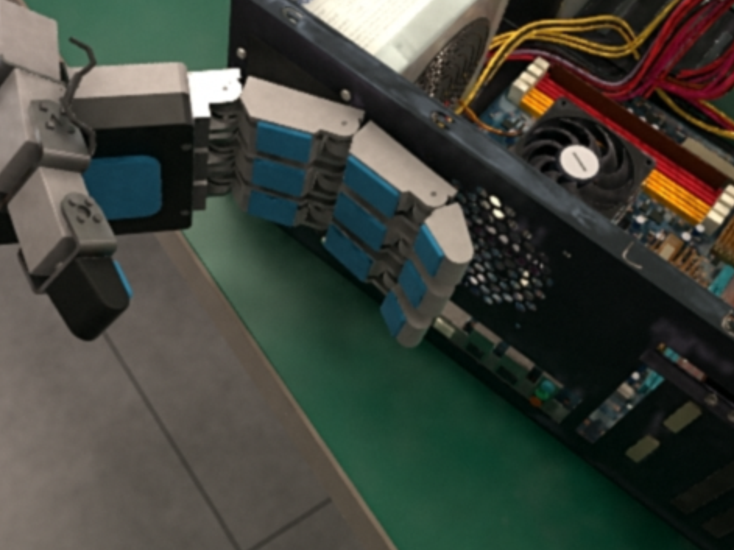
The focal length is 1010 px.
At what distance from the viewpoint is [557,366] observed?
54.7cm

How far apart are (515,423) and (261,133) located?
0.239 meters

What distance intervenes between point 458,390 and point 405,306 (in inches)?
4.11

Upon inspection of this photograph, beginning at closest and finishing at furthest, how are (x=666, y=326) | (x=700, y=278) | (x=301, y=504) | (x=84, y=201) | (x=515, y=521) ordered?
(x=84, y=201) < (x=666, y=326) < (x=515, y=521) < (x=700, y=278) < (x=301, y=504)

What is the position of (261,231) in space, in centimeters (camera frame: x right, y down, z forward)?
(-6.7, -2.8, 63.8)

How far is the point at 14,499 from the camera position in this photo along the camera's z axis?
127.4cm

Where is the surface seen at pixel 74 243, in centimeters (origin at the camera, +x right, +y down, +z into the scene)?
(-11.4, -1.2, 38.8)

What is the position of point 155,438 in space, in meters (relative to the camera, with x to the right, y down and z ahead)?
(-0.283, 0.219, 1.339)

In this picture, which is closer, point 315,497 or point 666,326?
point 666,326

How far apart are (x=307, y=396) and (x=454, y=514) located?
10.7 cm

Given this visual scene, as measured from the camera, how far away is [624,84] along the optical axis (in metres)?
0.691

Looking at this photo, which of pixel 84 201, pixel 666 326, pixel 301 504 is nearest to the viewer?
pixel 84 201

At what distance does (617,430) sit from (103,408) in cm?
93.7

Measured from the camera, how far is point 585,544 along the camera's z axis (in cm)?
57.8

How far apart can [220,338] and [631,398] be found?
89.4 cm

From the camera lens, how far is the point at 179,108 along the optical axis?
0.473m

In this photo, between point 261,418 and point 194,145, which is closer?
point 194,145

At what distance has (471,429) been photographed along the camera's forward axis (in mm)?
599

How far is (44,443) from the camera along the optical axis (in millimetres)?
1313

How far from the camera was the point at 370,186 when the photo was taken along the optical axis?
48.7 centimetres

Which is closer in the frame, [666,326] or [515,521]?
[666,326]

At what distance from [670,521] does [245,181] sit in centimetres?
30.9

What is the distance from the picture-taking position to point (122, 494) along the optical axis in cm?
129.8
